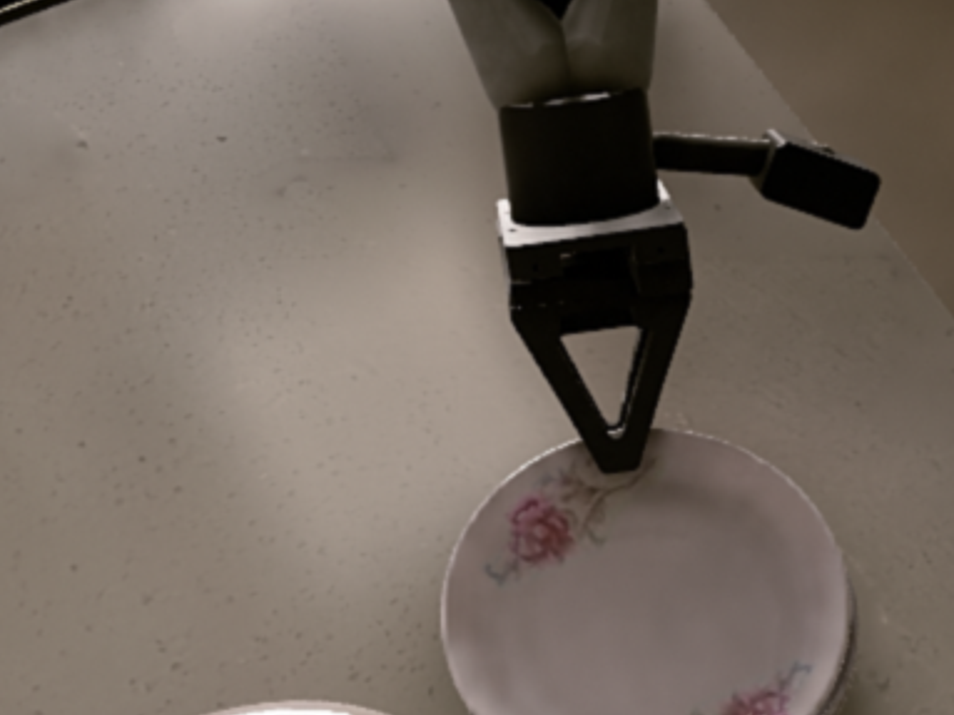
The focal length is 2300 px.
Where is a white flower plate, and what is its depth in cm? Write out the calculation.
Location: (653, 631)
Opposite edges: (443, 643), (848, 587)
Size in the image = sqrt((848 - 443)**2 + (643 - 587)**2) = 409 px
Actual size ~ 15.2 cm
Depth = focal length * actual size / size in the image = 2300 * 15.2 / 409 = 85.5 cm
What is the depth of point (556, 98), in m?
0.84
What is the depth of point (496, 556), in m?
0.88
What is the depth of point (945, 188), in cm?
213.6
